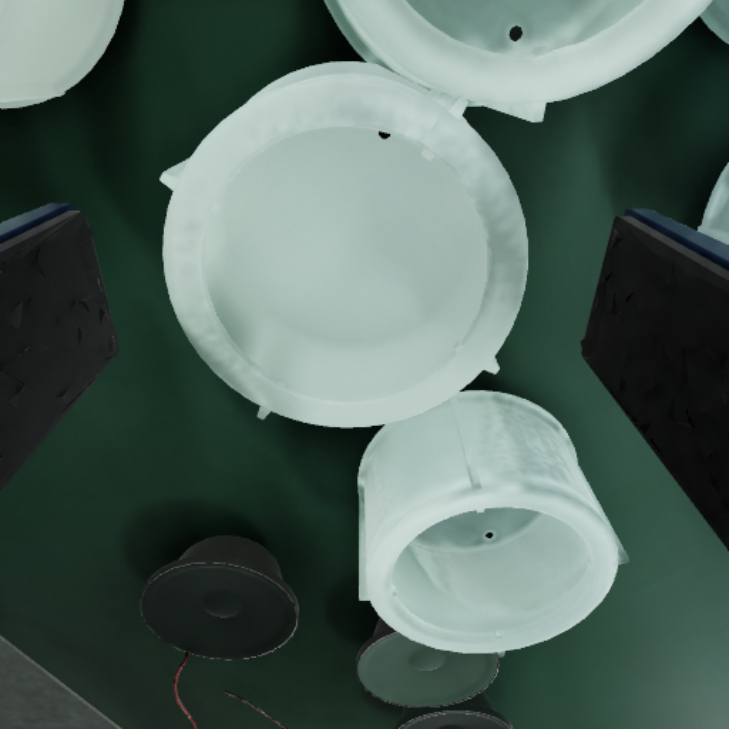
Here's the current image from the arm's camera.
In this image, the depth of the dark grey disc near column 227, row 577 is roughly 6 inches.
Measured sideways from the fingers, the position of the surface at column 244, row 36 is 1 inch to the left.
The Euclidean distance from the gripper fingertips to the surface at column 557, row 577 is 4 inches.
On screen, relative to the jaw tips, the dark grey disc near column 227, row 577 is lower.
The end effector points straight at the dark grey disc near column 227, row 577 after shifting 2 inches to the left and 4 inches down.
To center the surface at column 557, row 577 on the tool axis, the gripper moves 2 inches to the right and 4 inches down.
